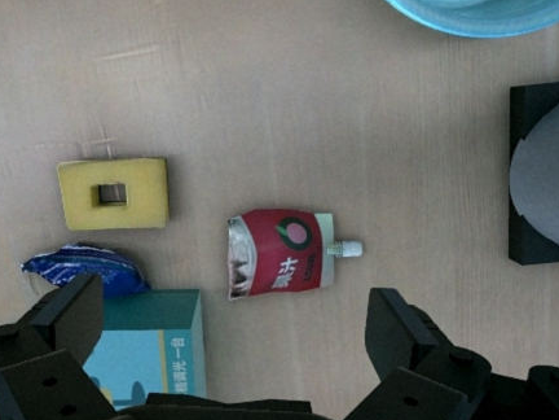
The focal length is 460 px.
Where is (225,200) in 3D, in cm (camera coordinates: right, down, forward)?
(-5.5, -1.0, 45.8)

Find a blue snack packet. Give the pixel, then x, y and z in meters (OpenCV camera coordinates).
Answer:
(57, 271), at (-0.219, 0.061, 0.433)

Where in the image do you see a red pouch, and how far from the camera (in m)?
[262,237], 0.444 m

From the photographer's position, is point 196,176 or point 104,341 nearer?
point 104,341

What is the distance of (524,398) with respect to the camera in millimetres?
102

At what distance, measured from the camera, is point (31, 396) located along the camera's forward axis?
0.234 feet

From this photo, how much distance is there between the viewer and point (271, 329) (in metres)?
0.492

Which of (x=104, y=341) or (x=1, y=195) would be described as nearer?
(x=104, y=341)

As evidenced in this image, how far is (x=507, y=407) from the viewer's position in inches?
3.92

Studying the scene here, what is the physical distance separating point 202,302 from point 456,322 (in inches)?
10.57

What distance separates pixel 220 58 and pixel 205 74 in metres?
0.021

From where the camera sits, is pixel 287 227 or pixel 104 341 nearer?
pixel 104 341

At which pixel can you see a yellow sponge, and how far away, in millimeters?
(83, 175), 413 millimeters

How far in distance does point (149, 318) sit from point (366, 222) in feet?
0.764

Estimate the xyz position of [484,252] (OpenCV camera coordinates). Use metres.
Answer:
(0.208, 0.043, 0.493)

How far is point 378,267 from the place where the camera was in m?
0.487

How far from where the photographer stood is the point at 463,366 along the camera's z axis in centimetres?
10.3

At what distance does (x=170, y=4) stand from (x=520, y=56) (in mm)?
333

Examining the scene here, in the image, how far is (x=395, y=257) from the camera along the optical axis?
1.594 feet

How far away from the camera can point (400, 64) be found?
445 mm
